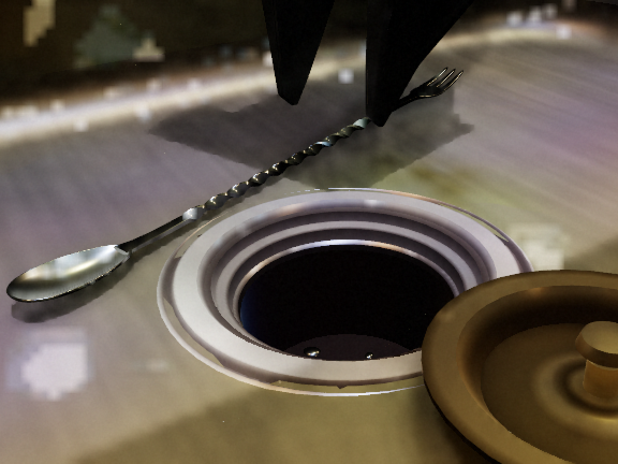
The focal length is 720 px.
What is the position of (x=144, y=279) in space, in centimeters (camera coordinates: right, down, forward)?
(-5.1, 1.5, 22.5)

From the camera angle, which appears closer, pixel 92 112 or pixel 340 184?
pixel 340 184

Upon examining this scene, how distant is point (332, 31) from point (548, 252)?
0.208m

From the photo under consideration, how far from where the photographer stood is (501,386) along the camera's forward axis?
168 mm

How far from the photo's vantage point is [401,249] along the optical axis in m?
0.255

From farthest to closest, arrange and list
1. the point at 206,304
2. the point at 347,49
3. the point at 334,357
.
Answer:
the point at 347,49
the point at 334,357
the point at 206,304

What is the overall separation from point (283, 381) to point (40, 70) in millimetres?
212

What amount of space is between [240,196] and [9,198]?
0.286ft

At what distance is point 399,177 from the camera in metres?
0.282

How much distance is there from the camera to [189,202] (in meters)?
0.268

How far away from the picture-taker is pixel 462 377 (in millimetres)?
161

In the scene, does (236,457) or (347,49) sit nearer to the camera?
(236,457)

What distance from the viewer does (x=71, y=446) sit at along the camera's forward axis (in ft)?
0.539

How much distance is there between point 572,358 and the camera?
0.573ft

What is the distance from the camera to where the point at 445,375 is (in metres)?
0.160

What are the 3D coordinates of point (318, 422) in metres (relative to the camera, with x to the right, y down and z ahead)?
(0.002, 0.044, 0.168)

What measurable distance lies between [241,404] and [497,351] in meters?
0.064
